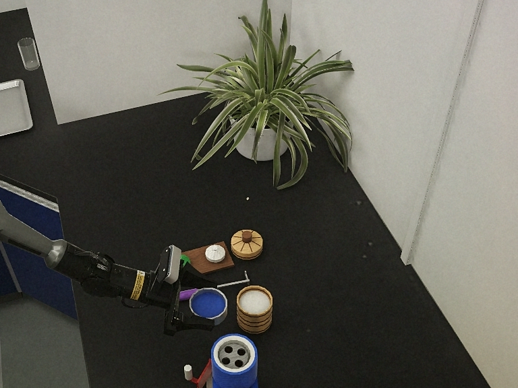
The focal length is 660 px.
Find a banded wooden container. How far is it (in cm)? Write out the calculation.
Position in the image: (253, 304)
Edge pixels: (254, 285), (254, 324)
Size in the image = 324 - 285 = 39 px
Actual size: about 8.0 cm
Depth = focal length * actual size / size in the image = 660 * 8.0 / 39 = 135.4 cm
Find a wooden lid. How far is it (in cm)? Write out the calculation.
Position in the image: (245, 242)
Edge pixels: (231, 244), (262, 244)
Size in the image = 262 - 231 = 31 px
Actual size: about 7.0 cm
Depth = focal length * actual size / size in the image = 660 * 7.0 / 31 = 149.0 cm
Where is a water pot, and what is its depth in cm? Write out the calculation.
Position in the image: (211, 304)
Edge pixels: (190, 297), (227, 311)
Size in the image = sqrt((227 - 190)^2 + (311 - 297)^2) = 40 px
Actual size: about 7.5 cm
Depth = focal length * actual size / size in the image = 660 * 7.5 / 40 = 123.8 cm
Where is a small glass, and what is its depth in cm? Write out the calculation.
Position in the image: (31, 50)
Edge pixels: (24, 38), (32, 70)
Size in the image = sqrt((32 - 24)^2 + (70 - 38)^2) = 33 px
Actual size: about 10.1 cm
Depth = focal length * actual size / size in the image = 660 * 10.1 / 33 = 202.0 cm
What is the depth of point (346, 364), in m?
1.306
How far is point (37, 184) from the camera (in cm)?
174.3
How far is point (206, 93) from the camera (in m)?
1.963
